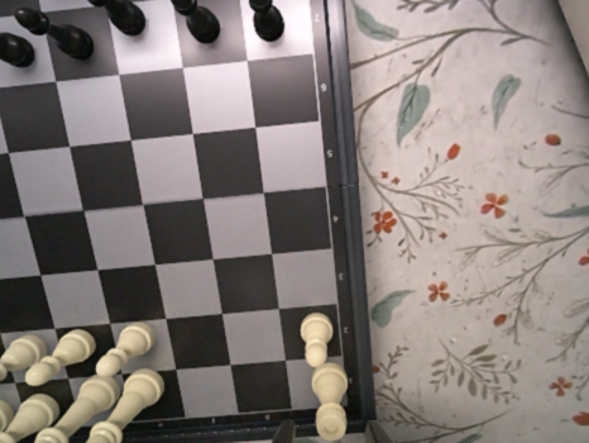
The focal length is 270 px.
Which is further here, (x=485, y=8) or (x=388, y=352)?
(x=388, y=352)

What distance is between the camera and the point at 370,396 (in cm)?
13.6

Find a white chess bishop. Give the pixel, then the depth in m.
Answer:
[39,409], 0.152 m

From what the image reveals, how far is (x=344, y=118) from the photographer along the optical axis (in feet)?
0.364

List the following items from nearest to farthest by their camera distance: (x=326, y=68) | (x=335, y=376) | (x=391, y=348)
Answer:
(x=326, y=68) < (x=335, y=376) < (x=391, y=348)

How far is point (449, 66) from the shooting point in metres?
0.123

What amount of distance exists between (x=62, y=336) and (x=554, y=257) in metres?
0.255

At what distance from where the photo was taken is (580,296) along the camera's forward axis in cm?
13.8

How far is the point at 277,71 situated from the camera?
11.3 centimetres

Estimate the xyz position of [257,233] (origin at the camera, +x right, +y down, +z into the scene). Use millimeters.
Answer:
(-15, 5, 128)

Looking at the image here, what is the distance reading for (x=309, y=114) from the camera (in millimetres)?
115

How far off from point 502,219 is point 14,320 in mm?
250

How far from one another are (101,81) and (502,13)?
0.185 meters

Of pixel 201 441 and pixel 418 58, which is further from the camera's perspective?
pixel 201 441

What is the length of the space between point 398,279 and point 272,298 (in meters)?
0.069

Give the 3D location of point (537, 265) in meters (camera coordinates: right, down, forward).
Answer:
(0.133, 0.023, 0.137)

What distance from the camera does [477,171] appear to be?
0.431 ft

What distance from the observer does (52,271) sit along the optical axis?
0.467 ft
